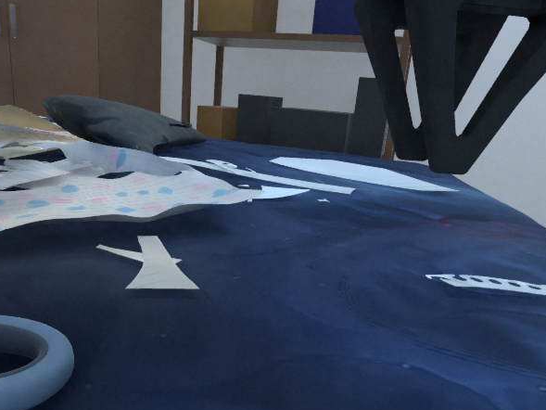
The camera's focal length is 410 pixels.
From the lens, the point at x=95, y=17 is about 173.1 cm away.
The depth of the spotted white paper sheet @ x=118, y=198 is 28.2 cm.
In this image, the depth of the white paper offcut @ x=383, y=175 is roughly 50.2 cm.
